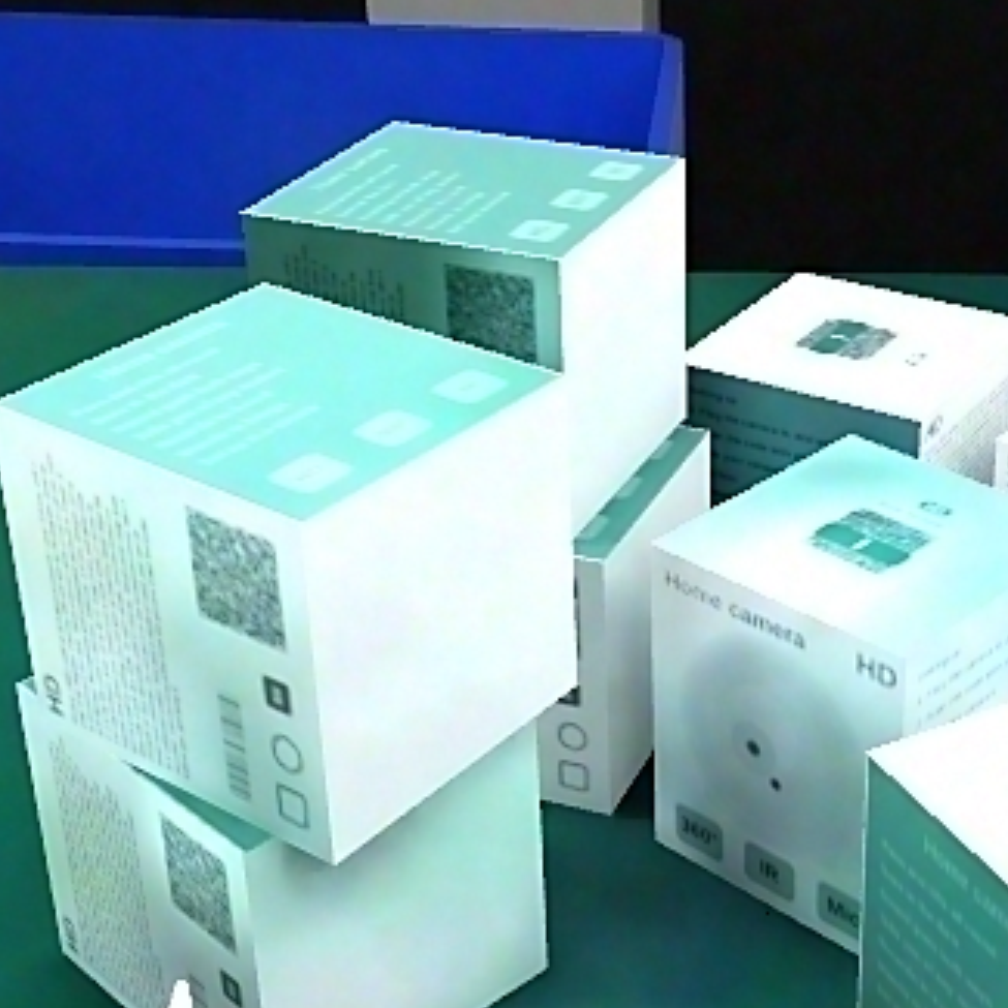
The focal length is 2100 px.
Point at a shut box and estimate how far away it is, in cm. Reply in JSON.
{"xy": [392, 578], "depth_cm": 45.5}
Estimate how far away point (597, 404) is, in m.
0.596
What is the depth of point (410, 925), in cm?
51.5
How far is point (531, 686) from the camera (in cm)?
51.1
